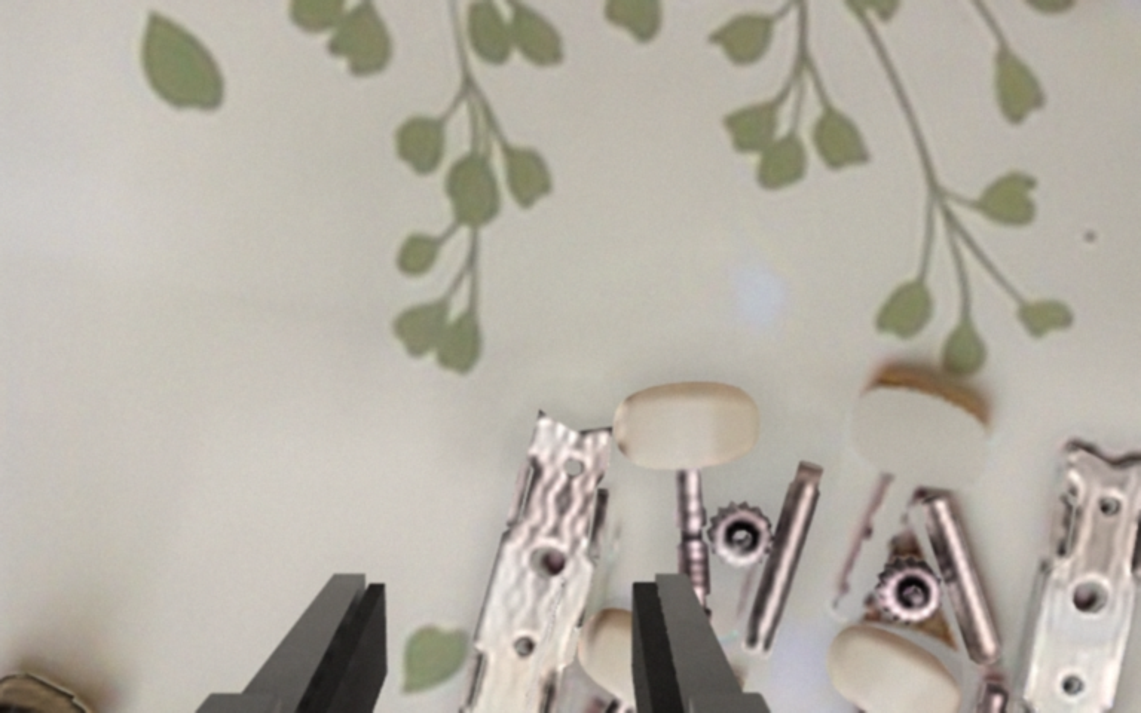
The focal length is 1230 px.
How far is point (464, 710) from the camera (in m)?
0.21
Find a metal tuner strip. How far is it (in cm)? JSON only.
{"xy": [513, 682], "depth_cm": 20.6}
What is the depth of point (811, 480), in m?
0.20
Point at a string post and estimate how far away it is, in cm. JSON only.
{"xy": [768, 590], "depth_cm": 20.2}
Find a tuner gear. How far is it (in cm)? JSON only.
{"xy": [926, 600], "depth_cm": 20.3}
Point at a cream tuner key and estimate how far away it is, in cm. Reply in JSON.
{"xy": [706, 434], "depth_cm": 19.6}
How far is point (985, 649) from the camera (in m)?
0.20
